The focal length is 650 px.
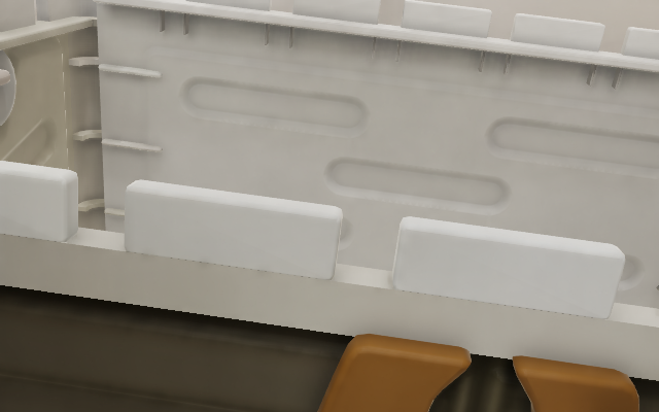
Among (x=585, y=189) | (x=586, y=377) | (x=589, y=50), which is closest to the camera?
(x=586, y=377)

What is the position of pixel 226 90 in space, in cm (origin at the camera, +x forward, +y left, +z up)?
(45.4, 7.2, 8.1)

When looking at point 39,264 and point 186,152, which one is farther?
point 186,152

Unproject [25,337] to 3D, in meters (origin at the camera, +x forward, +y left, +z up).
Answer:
(0.182, 0.085, -0.037)

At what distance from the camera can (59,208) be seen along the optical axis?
0.552ft

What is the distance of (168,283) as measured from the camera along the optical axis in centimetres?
17.2

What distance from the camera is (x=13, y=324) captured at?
0.594 ft

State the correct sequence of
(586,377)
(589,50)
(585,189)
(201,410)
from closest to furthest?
(586,377) → (201,410) → (589,50) → (585,189)

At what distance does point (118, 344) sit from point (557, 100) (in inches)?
13.60

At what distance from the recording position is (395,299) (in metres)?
0.168

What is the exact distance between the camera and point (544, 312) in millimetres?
165

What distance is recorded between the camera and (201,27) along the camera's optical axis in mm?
436

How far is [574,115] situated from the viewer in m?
0.434

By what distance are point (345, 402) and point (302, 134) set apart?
30.7 centimetres

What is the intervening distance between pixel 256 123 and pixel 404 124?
0.103m

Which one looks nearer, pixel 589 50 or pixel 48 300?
pixel 48 300

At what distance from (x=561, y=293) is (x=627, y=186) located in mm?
325

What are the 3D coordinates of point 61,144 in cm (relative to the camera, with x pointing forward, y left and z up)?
(45.4, 18.7, 4.3)

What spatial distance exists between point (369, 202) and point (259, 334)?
302 millimetres

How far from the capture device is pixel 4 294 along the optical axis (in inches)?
7.11

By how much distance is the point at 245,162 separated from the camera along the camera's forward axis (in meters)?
0.470

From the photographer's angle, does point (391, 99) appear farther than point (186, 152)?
No

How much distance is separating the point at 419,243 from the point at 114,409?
0.334 ft
